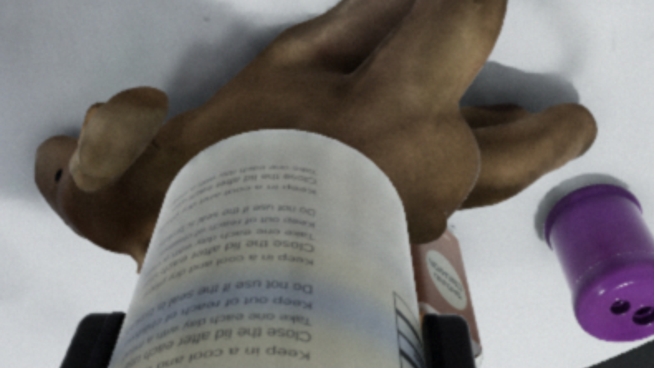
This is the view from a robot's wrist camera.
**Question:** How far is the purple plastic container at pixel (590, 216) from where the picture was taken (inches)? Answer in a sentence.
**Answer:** The depth of the purple plastic container at pixel (590, 216) is 11.1 in.

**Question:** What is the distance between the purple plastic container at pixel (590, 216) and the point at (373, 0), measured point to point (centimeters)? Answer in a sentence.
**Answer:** The estimated distance from the point at (373, 0) to the purple plastic container at pixel (590, 216) is 13.5 cm.

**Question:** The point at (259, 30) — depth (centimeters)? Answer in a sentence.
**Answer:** Along the camera's viewing axis, the point at (259, 30) is 25.8 cm out.

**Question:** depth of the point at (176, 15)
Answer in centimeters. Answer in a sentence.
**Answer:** The camera is separated from the point at (176, 15) by 25.6 cm.

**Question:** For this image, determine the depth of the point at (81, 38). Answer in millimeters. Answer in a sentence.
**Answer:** Looking through the camera, the point at (81, 38) is about 262 mm away.

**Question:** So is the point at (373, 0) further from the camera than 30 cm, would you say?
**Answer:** no

